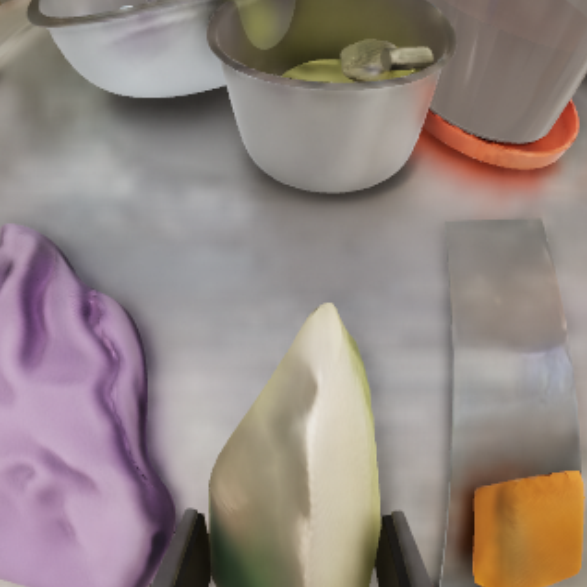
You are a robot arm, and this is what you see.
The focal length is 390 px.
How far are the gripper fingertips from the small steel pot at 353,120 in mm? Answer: Measured at the fingertips, my distance to the small steel pot at 353,120 is 172 mm.
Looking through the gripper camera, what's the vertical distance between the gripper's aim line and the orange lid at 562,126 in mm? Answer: The TCP, moving up or down in the tool frame to center on the orange lid at 562,126, needs to go 188 mm up.
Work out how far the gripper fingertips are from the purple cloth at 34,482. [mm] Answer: The straight-line distance between the gripper tips and the purple cloth at 34,482 is 122 mm.
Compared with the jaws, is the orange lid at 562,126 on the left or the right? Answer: Relative to the end effector, the orange lid at 562,126 falls on the right.
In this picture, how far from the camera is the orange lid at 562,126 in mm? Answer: The image puts the orange lid at 562,126 at a depth of 248 mm.
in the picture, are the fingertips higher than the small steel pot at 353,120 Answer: No.
